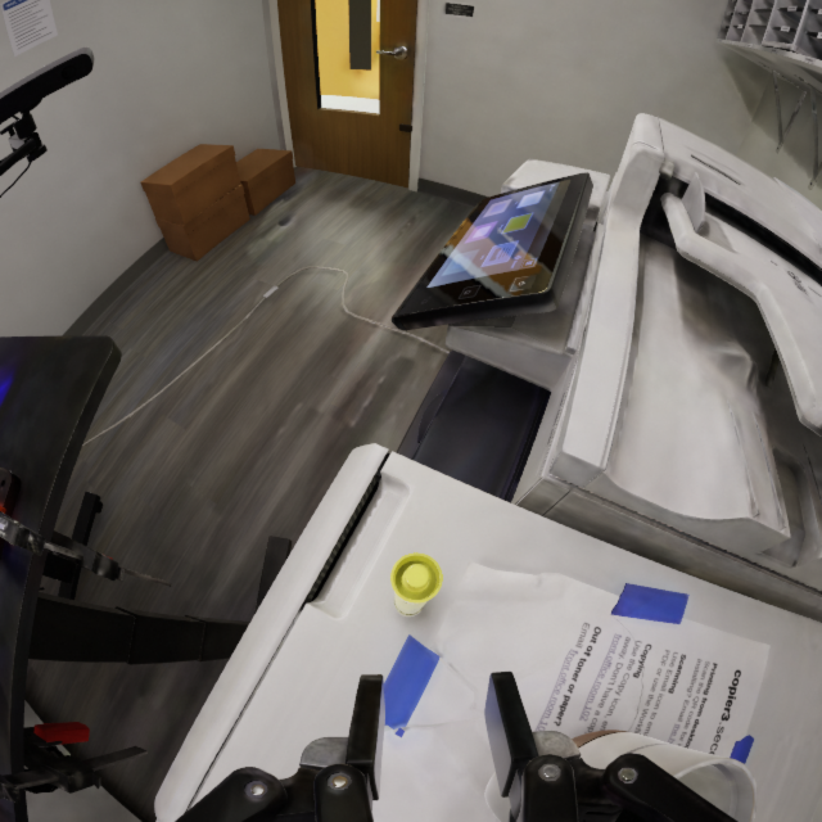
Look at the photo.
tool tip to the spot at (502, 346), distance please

I estimate 12.8 inches.

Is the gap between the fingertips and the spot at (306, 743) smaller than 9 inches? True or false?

True

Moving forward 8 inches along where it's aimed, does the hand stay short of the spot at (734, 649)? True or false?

False

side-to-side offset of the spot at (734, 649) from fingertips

About 9.5 inches to the right, I think.

